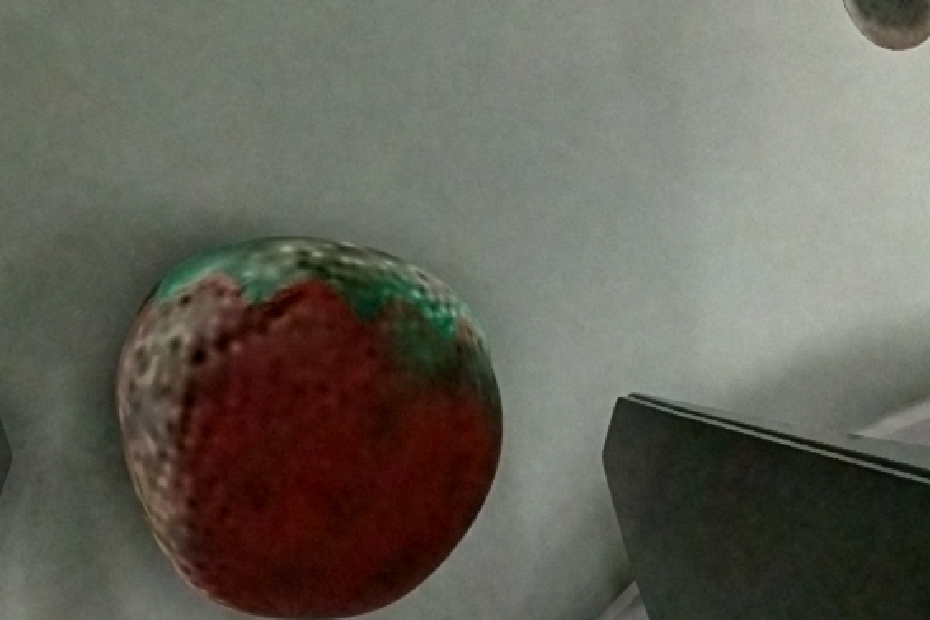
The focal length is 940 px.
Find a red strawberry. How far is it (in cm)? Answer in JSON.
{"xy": [370, 431], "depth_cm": 9.8}
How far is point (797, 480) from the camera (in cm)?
7.0
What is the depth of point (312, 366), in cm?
9.8
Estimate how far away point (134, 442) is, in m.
0.107
